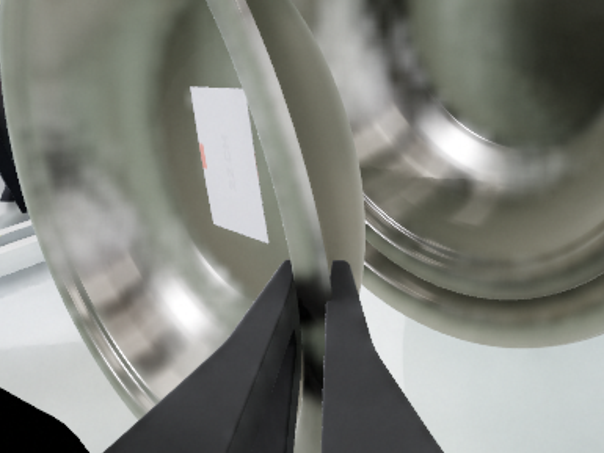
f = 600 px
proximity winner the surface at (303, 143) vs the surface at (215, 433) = The surface at (215, 433).
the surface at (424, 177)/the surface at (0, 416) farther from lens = The surface at (424, 177).
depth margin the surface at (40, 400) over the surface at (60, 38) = 0.30 m.
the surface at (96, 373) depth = 0.57 m.
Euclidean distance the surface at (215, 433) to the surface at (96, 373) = 0.55 m.
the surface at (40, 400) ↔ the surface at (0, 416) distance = 0.60 m.
